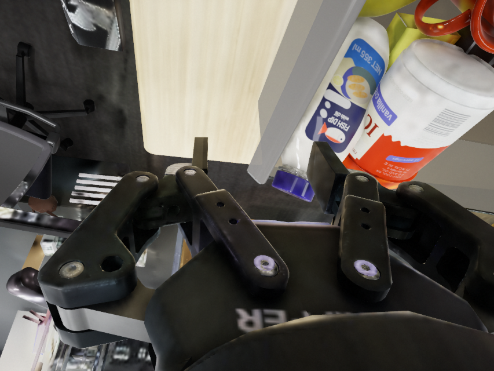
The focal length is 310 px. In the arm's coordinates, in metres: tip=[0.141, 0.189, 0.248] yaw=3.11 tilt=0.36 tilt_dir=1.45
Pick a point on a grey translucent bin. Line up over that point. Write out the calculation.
Grey translucent bin: pixel (312, 26)
Where the gripper would land: (249, 1)
Offset right in the image ≈ 0.034 m
Offset up in the image ≈ 0.031 m (measured parallel to the ground, though from here the point appears below the landing spot)
Image right, in the arm's axes = (cos(yaw), sin(yaw)) = (cos(3.11), sin(3.11)) = (-1.000, 0.032)
Image up, in the arm's axes = (-sin(yaw), cos(yaw)) = (-0.032, -1.000)
Move = offset right * image right + offset up * image up = 0.034 * (-1.000, 0.032) + 0.031 * (-0.032, -1.000) = (-0.035, -0.030) m
Target = tip + move = (0.141, 0.189) + (-0.035, -0.030) = (0.106, 0.159) m
Length of the move = sqrt((-0.035)^2 + (-0.030)^2) = 0.046 m
Already lined up (within 0.02 m)? 0.046 >= 0.02, so no
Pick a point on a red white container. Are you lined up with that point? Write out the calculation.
Red white container: pixel (410, 91)
Where the gripper would land: (249, 1)
Offset right in the image ≈ 0.132 m
Offset up in the image ≈ -0.024 m
Image right, in the arm's axes = (cos(yaw), sin(yaw)) = (cos(3.11), sin(3.11)) = (-1.000, 0.032)
Image up, in the arm's axes = (-sin(yaw), cos(yaw)) = (-0.032, -1.000)
Move = offset right * image right + offset up * image up = 0.132 * (-1.000, 0.032) + (-0.024) * (-0.032, -1.000) = (-0.131, 0.028) m
Target = tip + move = (0.141, 0.189) + (-0.131, 0.028) = (0.010, 0.217) m
Length of the move = sqrt((-0.131)^2 + 0.028^2) = 0.134 m
Lined up (within 0.02 m)? 0.134 >= 0.02, so no
